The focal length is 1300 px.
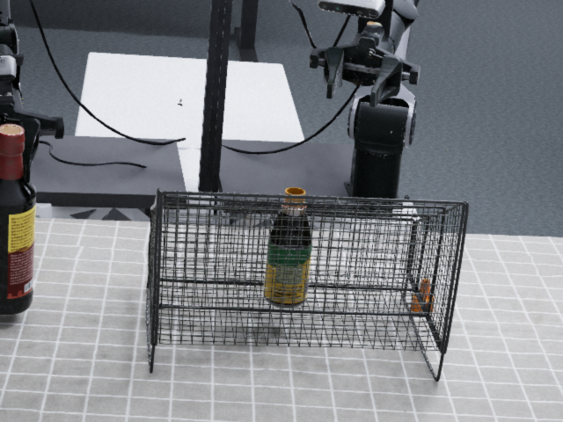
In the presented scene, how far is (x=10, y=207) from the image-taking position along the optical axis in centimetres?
152.6

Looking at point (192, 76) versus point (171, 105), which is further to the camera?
point (192, 76)

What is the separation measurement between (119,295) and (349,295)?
0.31 m

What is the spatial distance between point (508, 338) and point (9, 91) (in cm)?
71.1

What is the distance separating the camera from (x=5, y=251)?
61.30 inches

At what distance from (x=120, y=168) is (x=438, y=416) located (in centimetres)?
74.7

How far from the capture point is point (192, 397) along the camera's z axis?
1.50 meters

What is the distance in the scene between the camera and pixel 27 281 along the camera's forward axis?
5.243ft

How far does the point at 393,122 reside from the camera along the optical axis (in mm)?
1937

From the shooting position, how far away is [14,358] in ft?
5.07

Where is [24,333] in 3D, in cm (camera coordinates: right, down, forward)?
(-31.7, 15.1, 160.3)

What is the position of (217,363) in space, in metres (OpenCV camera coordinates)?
(-0.077, 0.185, 1.578)

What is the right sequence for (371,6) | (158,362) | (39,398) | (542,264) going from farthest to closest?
(542,264) → (371,6) → (158,362) → (39,398)

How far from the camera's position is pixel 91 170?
2.02m

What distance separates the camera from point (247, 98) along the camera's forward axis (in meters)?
2.47

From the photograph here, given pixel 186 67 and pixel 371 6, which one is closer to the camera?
pixel 371 6

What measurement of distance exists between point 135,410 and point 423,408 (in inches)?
13.25
